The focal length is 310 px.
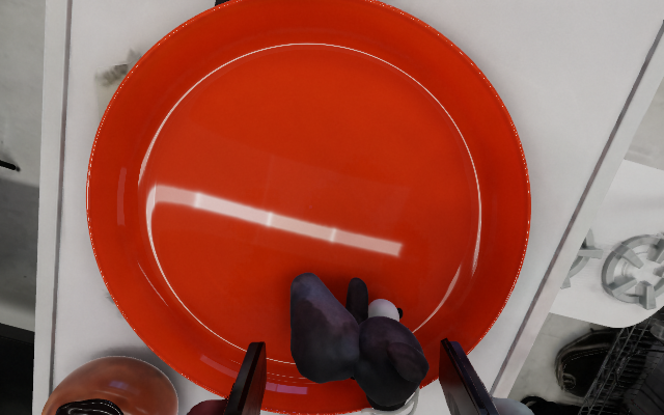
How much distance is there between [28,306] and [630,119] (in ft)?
5.097

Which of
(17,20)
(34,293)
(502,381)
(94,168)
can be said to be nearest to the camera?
(94,168)

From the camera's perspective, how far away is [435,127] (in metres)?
0.136

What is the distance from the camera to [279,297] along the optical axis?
15.4 centimetres

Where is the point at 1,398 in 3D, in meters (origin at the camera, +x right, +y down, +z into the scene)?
(-0.326, 0.189, 0.305)

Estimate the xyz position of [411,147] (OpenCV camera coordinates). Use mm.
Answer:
(35, -27, 137)

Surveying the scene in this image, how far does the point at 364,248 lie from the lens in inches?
5.83

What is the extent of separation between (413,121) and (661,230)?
693mm

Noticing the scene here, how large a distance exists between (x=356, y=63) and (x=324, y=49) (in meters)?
0.014

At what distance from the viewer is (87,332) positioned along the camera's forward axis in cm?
16.2

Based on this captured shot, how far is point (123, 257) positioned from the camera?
0.461 feet

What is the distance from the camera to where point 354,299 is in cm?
13.9

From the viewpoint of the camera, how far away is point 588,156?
14.2 centimetres

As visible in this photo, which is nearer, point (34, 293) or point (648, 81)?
point (648, 81)

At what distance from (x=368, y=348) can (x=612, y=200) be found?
24.78 inches

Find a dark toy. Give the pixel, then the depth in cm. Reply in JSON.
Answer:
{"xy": [375, 343], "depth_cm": 12.2}

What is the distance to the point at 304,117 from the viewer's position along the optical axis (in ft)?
0.438

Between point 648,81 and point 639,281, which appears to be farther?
point 639,281
